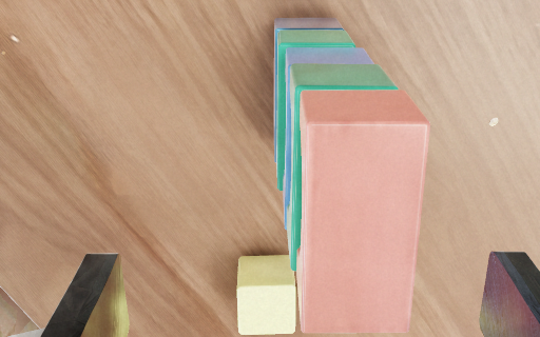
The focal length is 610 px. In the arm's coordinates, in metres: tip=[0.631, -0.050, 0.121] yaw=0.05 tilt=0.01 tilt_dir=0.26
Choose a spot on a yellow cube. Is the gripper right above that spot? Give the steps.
Yellow cube: at (272, 308)
Spot straight below the gripper: (297, 203)
Error right in the image ≈ -0.006 m
Error up in the image ≈ -0.099 m
Image right, in the arm's axes = (cos(yaw), sin(yaw)) = (cos(0.05), sin(0.05)) = (0.999, 0.050)
Image up, in the arm's axes = (-sin(yaw), cos(yaw)) = (-0.050, 0.999)
Move = error right * image right + error up * image up = -0.006 * (0.999, 0.050) + (-0.099) * (-0.050, 0.999) = (-0.001, -0.099) m
Target = tip + move = (0.631, -0.050) + (-0.001, -0.099) = (0.630, -0.149) m
Distance to move = sqrt((-0.001)^2 + (-0.099)^2) = 0.099 m
Lined up (within 0.02 m)? 0.099 >= 0.02, so no
